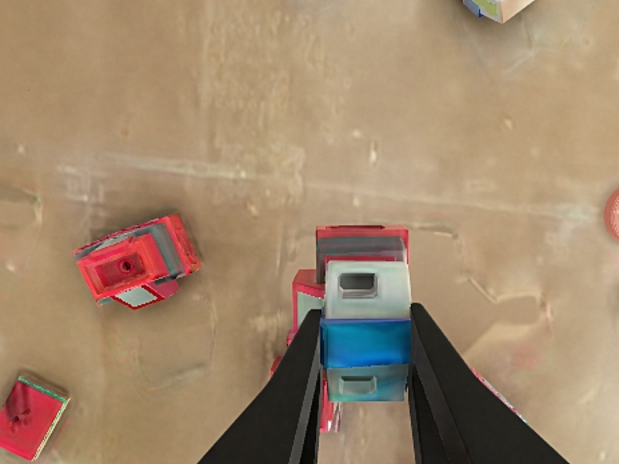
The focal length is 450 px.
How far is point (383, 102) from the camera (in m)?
0.211
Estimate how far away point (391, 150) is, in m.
0.215
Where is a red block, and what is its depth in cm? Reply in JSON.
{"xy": [152, 251], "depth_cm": 19.7}
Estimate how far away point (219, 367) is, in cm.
23.6
